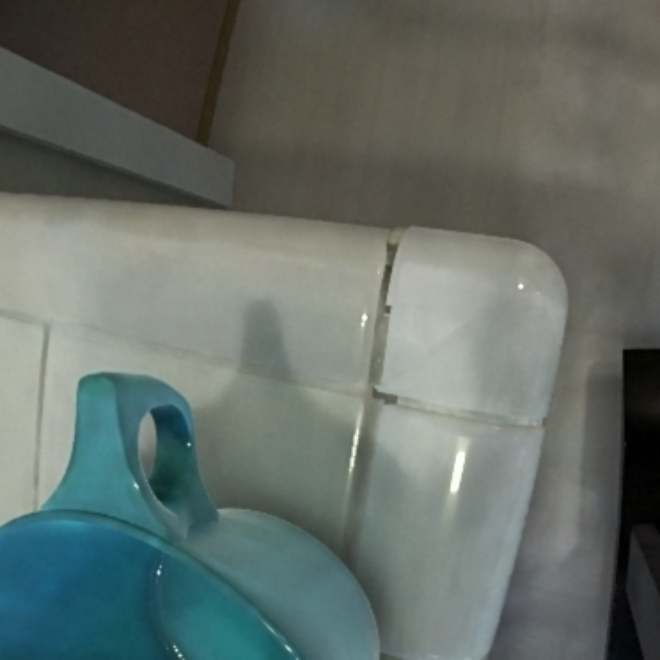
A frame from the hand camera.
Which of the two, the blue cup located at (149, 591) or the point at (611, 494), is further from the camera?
The point at (611, 494).
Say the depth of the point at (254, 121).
119.3 centimetres.
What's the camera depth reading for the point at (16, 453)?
19.1 centimetres.
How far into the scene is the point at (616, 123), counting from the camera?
97.4 centimetres.
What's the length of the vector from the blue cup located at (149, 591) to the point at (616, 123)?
105.6 centimetres.
